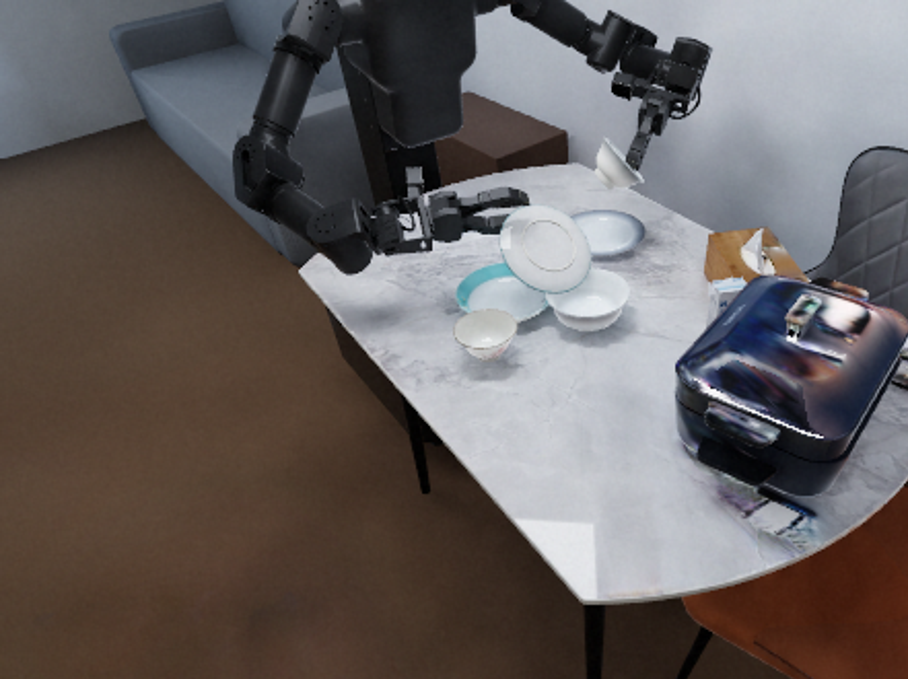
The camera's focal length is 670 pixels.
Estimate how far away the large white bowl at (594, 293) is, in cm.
132.3
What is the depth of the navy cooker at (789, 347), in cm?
91.3
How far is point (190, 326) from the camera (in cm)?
268.3
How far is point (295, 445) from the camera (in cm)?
215.1
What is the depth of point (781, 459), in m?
0.90
